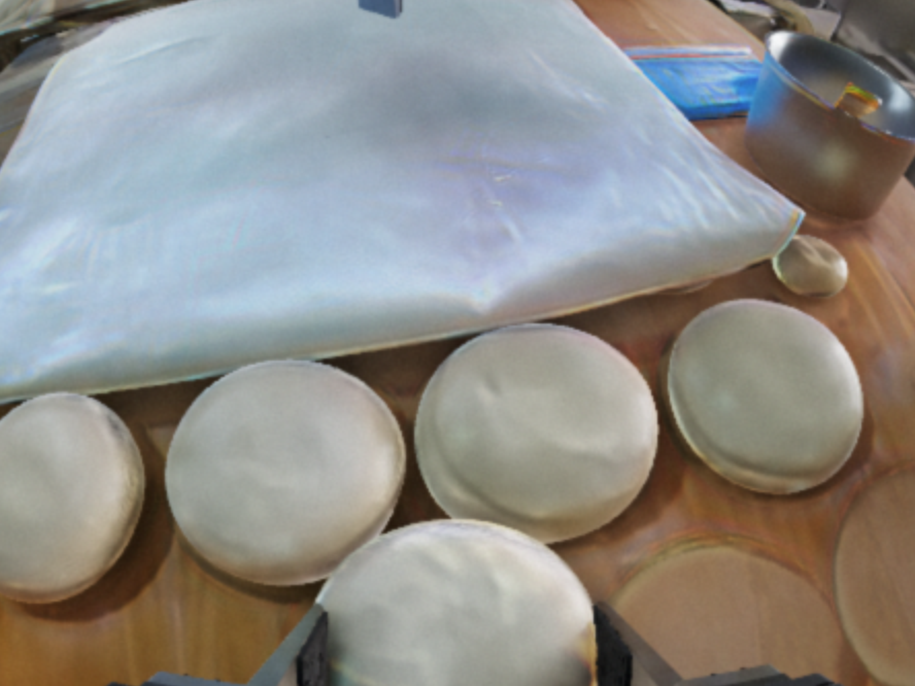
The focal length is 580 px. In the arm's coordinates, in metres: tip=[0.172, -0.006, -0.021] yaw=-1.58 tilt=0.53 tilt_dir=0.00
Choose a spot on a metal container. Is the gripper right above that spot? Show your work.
Metal container: pixel (841, 153)
Spot straight below the gripper: (460, 645)
Offset right in the image ≈ 0.244 m
Offset up in the image ≈ 0.246 m
Image right, in the arm's axes = (cos(yaw), sin(yaw)) = (cos(-1.58), sin(-1.58)) = (-0.009, -1.000)
Image up, in the arm's axes = (-sin(yaw), cos(yaw)) = (1.000, -0.009)
Move = offset right · image right + offset up · image up = 0.244 · (-0.009, -1.000) + 0.246 · (1.000, -0.009) = (0.244, -0.246) m
New position = tip + move = (0.172, -0.006) + (0.244, -0.246) = (0.416, -0.252) m
Distance to move = √(0.244² + (-0.246)²) = 0.346 m
Lined up (within 0.02 m)? 0.346 ≥ 0.02, so no
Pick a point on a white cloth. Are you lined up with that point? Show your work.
White cloth: pixel (374, 227)
Spot straight below the gripper: (460, 645)
Offset right in the image ≈ -0.039 m
Offset up in the image ≈ 0.174 m
Image right, in the arm's axes = (cos(yaw), sin(yaw)) = (cos(-1.58), sin(-1.58)) = (-0.009, -1.000)
Image up, in the arm's axes = (-sin(yaw), cos(yaw)) = (1.000, -0.009)
Move = offset right · image right + offset up · image up = -0.039 · (-0.009, -1.000) + 0.174 · (1.000, -0.009) = (0.174, 0.037) m
New position = tip + move = (0.172, -0.006) + (0.174, 0.037) = (0.346, 0.031) m
Distance to move = √(0.174² + 0.037²) = 0.178 m
Lined up (within 0.02 m)? 0.178 ≥ 0.02, so no
